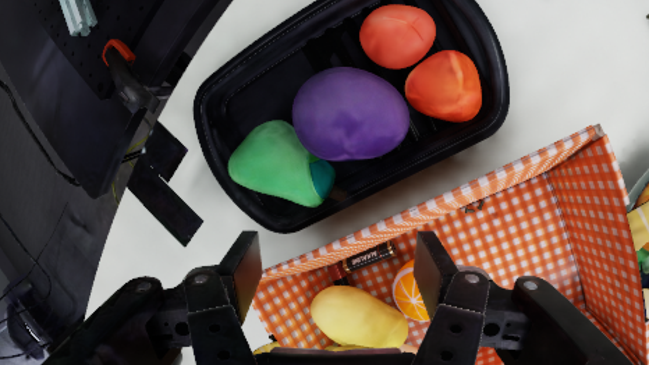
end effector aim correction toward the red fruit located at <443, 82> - right: 6.8 centimeters; up: 7.5 centimeters
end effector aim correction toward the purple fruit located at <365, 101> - right: 1.7 centimeters; up: 6.1 centimeters
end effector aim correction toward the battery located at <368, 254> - right: 2.6 centimeters; down: 6.8 centimeters
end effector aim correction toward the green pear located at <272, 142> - left: 4.7 centimeters; up: 3.1 centimeters
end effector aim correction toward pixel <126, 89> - left: 18.6 centimeters; up: 8.4 centimeters
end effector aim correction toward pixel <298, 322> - left: 3.2 centimeters; down: 11.2 centimeters
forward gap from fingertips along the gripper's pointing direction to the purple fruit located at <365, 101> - 7.8 centimeters
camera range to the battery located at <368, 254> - 27.8 centimeters
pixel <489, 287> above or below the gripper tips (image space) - below
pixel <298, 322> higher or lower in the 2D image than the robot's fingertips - lower
